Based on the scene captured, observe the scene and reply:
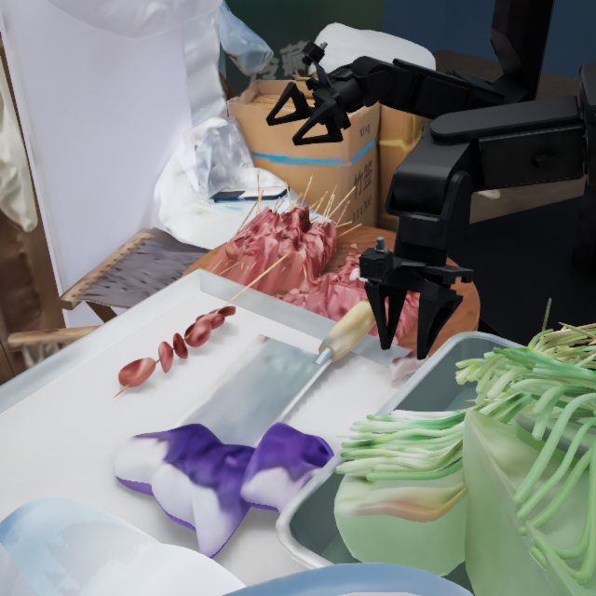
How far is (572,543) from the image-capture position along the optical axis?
45.9 cm

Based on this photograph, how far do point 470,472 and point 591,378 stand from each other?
11.2 cm

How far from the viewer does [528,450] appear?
55.7 cm

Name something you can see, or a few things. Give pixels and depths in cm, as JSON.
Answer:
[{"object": "meat skewer", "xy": [138, 374], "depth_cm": 86.7}, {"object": "purple white cloth", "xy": [203, 474], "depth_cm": 71.4}]

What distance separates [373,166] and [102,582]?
158.8cm

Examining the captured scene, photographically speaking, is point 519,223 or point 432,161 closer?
point 432,161

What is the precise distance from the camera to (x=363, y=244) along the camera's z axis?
143.8cm

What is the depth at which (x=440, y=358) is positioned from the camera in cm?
82.6

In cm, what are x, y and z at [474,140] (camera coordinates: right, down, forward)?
(18.3, -16.4, 85.8)

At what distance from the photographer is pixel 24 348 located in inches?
53.90

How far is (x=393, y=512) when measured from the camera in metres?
0.613

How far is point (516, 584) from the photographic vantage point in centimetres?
48.6

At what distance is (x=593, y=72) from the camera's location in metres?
0.822

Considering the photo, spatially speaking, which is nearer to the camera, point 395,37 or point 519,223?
point 519,223

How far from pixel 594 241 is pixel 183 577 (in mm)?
1195

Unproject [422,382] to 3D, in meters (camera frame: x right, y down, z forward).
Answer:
(0.120, 0.082, 0.799)

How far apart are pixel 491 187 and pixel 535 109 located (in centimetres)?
9.2

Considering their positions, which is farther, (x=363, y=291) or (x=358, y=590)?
(x=363, y=291)
